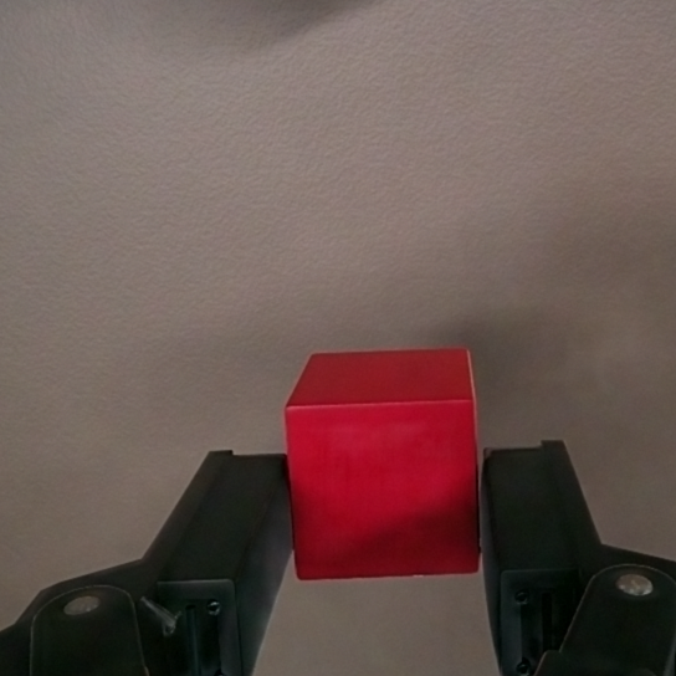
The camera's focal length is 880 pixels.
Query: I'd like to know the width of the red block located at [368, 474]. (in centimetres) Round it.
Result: 3 cm.
